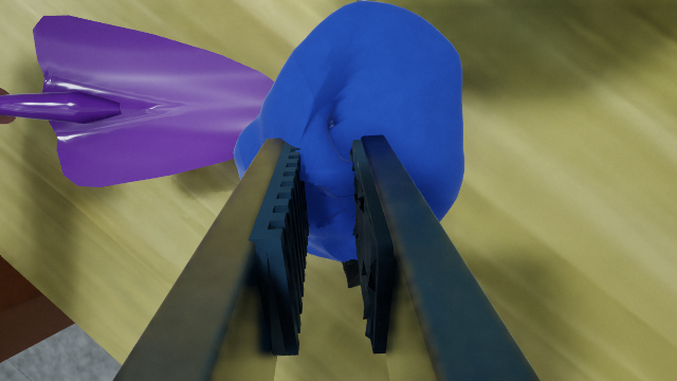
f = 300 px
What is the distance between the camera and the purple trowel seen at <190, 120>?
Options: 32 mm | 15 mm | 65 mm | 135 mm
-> 135 mm
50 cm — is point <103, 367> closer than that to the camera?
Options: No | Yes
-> No
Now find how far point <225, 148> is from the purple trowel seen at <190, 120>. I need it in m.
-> 0.021 m
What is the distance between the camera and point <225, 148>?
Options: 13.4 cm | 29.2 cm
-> 13.4 cm
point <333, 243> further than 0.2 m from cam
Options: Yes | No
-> No
